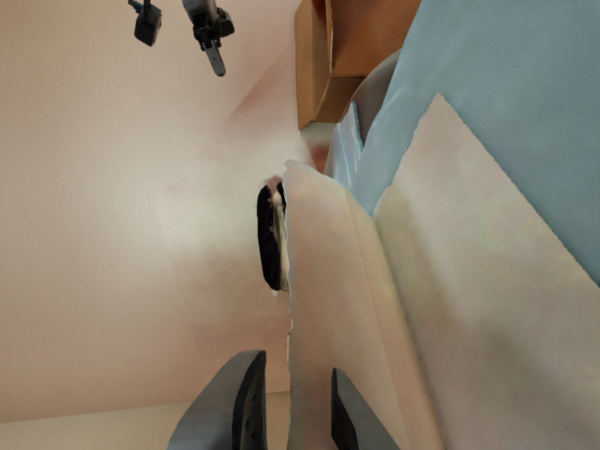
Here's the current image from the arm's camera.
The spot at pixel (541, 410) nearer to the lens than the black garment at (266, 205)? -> yes
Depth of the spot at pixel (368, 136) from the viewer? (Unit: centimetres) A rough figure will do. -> around 29 cm
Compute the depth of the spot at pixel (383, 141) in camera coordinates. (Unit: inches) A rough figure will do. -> around 10 in
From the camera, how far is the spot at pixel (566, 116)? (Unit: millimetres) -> around 96 mm
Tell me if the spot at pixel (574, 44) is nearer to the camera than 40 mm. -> no
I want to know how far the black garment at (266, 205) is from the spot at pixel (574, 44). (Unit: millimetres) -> around 545 mm
